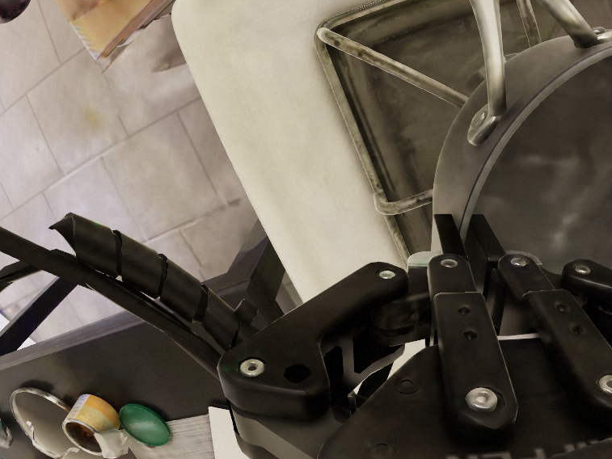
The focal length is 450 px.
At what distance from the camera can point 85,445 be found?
25.10 inches

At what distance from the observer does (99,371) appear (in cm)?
62.2

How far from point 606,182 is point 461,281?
0.536 ft

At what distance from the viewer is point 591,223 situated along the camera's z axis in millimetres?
222

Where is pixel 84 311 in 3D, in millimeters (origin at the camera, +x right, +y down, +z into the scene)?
(-844, 311, 1573)

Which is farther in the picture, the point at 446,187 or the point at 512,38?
the point at 512,38

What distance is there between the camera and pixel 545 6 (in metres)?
0.113

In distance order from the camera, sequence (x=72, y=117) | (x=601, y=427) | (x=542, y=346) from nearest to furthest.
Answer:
1. (x=601, y=427)
2. (x=542, y=346)
3. (x=72, y=117)

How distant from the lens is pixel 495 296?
124 mm

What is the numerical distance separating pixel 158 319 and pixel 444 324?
0.077 meters

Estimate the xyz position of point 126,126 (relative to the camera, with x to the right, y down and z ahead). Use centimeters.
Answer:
(-53.4, -29.0, 124.6)

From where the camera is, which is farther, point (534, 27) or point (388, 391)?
point (534, 27)

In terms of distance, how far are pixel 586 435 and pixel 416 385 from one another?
1.35 inches

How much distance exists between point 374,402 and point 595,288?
71 mm

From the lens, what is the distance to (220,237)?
4.437 feet

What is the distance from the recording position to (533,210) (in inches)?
8.80

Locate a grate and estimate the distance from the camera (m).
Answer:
(439, 90), 0.209 m

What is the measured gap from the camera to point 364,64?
0.853ft
